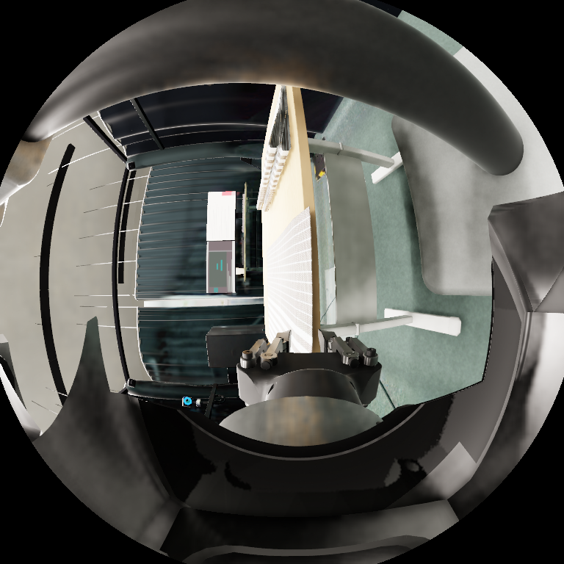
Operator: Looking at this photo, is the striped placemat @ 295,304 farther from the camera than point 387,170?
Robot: No
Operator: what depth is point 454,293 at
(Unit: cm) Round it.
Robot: 35 centimetres
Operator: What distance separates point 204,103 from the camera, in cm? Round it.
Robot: 112 centimetres
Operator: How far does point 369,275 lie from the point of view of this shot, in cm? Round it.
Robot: 74 centimetres
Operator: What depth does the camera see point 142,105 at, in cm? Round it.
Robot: 92 centimetres
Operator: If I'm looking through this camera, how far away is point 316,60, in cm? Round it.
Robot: 9 centimetres
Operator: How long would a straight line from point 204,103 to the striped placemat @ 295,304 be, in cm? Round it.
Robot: 180 centimetres
